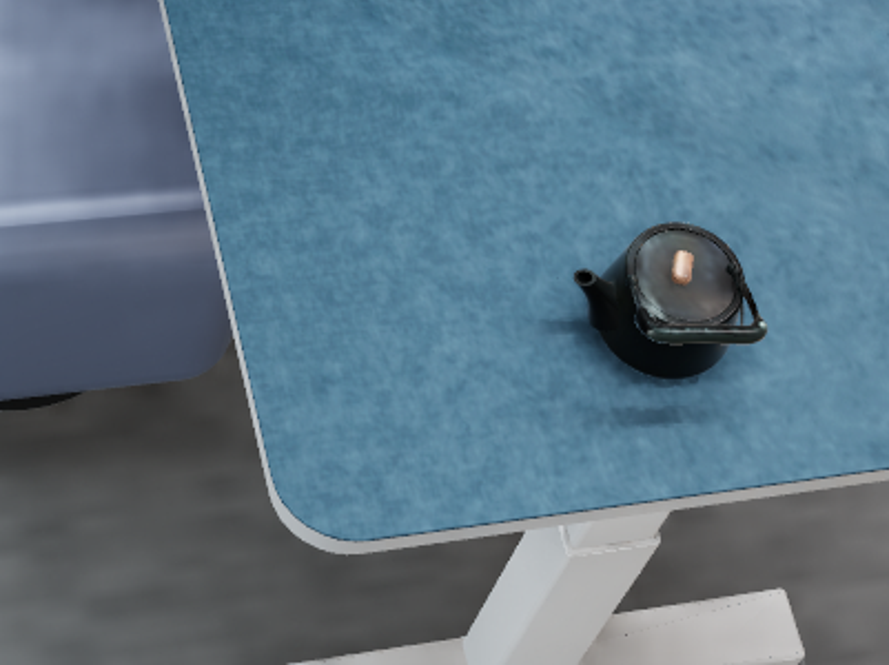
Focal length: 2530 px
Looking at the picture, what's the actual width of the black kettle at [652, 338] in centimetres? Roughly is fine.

10 cm

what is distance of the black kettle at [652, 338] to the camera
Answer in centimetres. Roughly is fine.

152 cm

